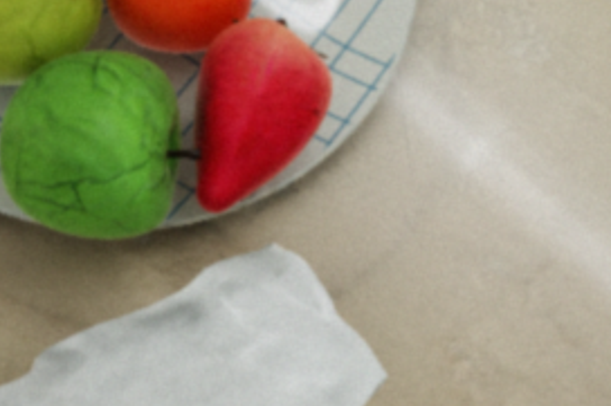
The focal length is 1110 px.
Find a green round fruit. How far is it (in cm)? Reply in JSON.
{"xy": [122, 142], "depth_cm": 38.1}
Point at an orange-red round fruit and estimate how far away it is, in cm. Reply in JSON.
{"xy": [171, 7], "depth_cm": 42.8}
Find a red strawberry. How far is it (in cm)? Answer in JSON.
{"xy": [236, 90], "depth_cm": 40.7}
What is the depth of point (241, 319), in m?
0.36
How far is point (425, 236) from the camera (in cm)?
46.3
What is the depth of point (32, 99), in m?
0.39
